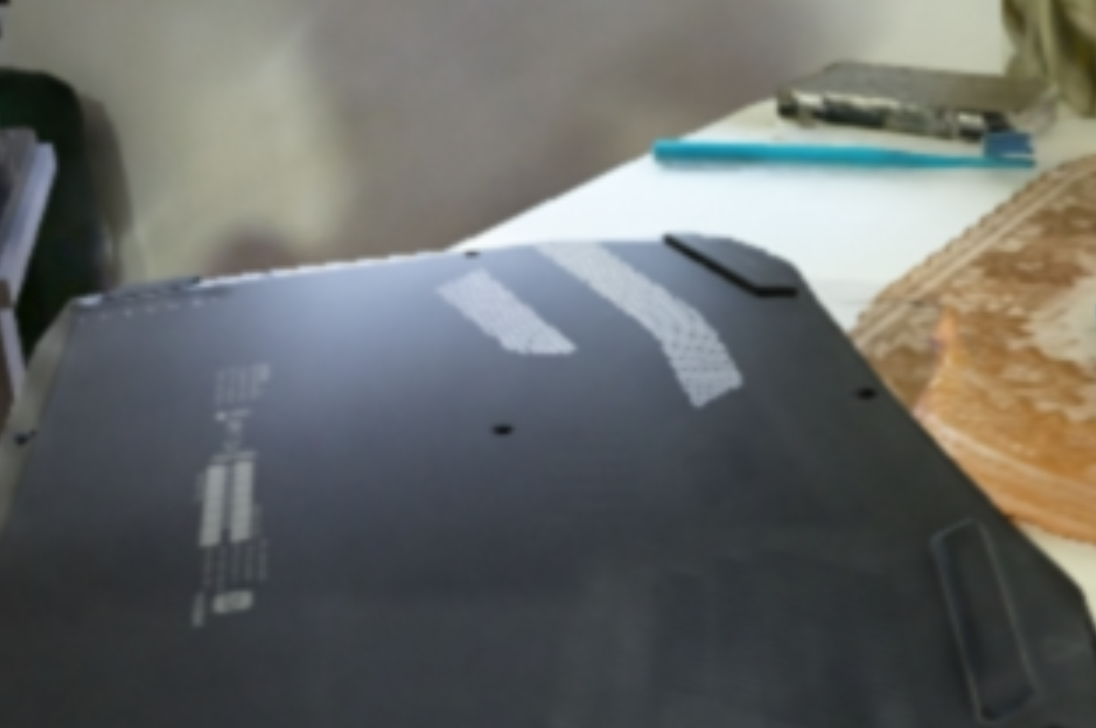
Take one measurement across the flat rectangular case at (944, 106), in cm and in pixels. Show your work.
True span ≈ 14.5 cm
Endpoints: (778, 90), (1056, 117)
Span in the image = √((1056 - 778)² + (117 - 90)²) = 279 px
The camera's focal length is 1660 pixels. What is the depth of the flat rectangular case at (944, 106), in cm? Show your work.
Distance = focal length × true span / span in the image = 1660 × 14.5 / 279 = 86.3 cm
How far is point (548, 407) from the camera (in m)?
0.481
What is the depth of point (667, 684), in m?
0.347
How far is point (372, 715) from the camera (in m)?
0.336
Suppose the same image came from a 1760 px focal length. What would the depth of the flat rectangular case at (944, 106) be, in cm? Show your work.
Distance = focal length × true span / span in the image = 1760 × 14.5 / 279 = 91.5 cm
